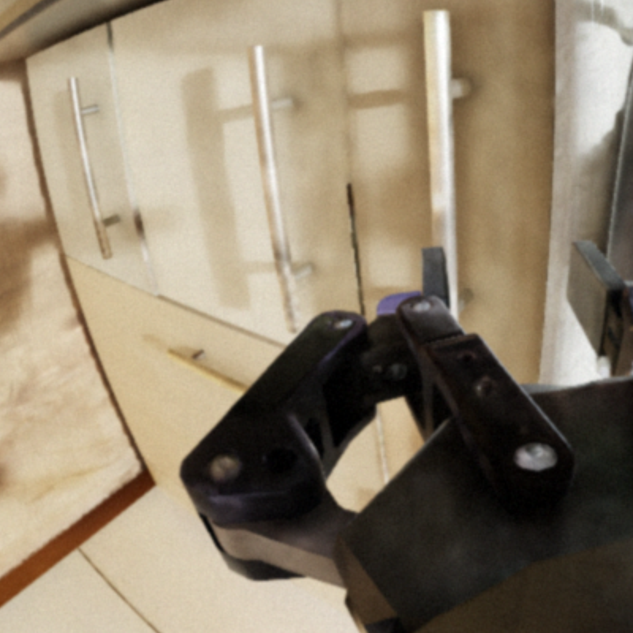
- sensor-to-drawer near (x=272, y=198) distance (meters): 0.326
- distant one of the spot at pixel (x=404, y=235), the spot at pixel (x=34, y=284): spot at pixel (x=34, y=284)
- depth offset the spot at pixel (x=182, y=622) relative to the spot at pixel (x=483, y=18) (meters): 0.505
- sensor-to-spot at pixel (x=486, y=317) distance (meters): 0.293
- the spot at pixel (x=356, y=67) or the spot at pixel (x=290, y=504) in front: spot at pixel (x=290, y=504)
